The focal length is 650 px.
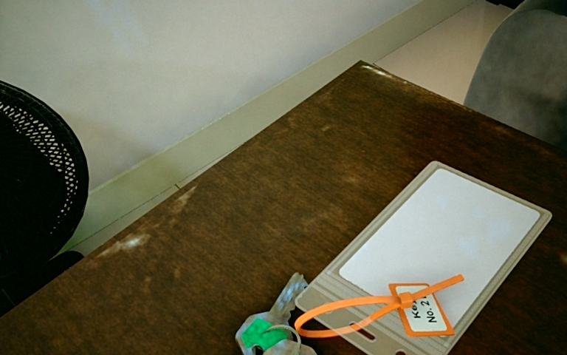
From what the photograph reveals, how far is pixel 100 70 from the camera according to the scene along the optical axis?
3.892 ft

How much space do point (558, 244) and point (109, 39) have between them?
1.009 meters

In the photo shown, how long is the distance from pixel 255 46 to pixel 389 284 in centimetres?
116.2

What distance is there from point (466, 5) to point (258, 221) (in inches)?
63.91

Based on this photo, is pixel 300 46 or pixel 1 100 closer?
pixel 1 100

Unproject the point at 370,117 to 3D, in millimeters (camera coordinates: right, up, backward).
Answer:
(51, 35, -381)

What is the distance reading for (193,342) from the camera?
0.289 meters

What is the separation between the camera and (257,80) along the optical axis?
1447 mm

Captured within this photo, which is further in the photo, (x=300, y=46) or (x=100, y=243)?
(x=300, y=46)

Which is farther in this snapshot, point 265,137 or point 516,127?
point 516,127

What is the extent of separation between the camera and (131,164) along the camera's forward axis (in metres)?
1.344

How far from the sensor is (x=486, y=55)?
501 mm

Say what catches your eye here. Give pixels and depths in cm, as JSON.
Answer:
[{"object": "clear badge holder", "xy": [417, 308], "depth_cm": 27.5}]

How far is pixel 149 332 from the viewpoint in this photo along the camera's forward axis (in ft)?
0.970

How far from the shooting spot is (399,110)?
383 mm

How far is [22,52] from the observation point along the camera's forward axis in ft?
3.531

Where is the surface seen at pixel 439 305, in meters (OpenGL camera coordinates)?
(0.067, -0.055, -0.277)

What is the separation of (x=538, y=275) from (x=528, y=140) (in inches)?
3.55
